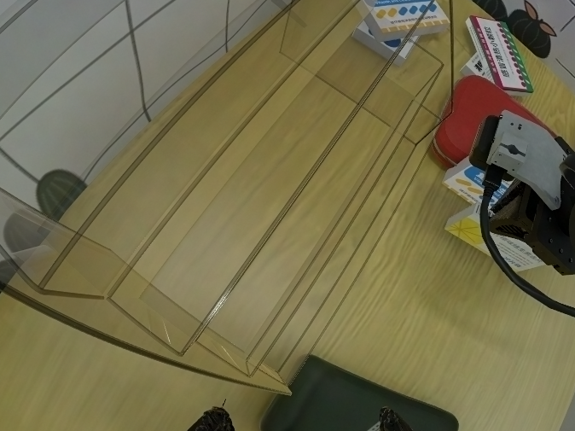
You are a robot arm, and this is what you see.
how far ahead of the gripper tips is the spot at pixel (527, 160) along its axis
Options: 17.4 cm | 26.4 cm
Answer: 17.4 cm
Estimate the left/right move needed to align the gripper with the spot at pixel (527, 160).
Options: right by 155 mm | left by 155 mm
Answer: right by 155 mm
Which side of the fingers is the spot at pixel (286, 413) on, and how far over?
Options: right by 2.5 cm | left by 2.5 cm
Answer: left by 2.5 cm
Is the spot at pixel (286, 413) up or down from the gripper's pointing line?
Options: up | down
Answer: down
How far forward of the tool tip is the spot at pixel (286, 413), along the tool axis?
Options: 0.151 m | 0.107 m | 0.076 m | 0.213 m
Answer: 0.151 m
